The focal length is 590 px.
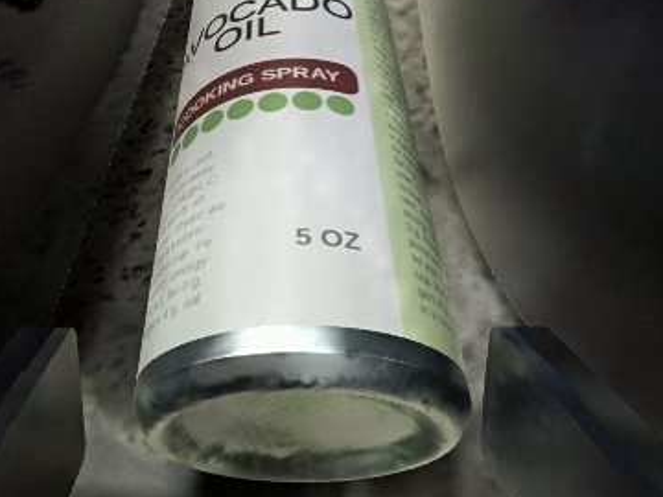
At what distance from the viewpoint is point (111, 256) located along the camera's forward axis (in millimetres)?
150

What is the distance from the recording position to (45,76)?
0.11 meters

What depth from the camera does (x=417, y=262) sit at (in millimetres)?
92

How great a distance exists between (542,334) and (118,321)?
96mm

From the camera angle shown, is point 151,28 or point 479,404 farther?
point 151,28

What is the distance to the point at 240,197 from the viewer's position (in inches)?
3.52

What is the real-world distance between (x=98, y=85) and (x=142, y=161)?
0.129 ft

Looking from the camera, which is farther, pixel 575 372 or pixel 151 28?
pixel 151 28

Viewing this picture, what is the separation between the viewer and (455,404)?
87 mm

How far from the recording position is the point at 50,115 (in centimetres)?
11.2

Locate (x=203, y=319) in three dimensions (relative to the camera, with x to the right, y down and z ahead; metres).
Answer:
(-0.018, 0.009, 0.080)

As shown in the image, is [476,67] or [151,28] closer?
[476,67]

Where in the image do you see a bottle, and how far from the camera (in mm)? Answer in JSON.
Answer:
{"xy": [299, 310], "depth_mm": 78}

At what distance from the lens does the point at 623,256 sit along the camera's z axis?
3.31 inches

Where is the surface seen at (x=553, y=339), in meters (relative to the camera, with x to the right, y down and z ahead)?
(0.029, 0.012, 0.085)

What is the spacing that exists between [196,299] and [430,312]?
33mm

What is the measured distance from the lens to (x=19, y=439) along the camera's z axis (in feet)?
0.21

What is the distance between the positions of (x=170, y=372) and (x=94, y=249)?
86 millimetres
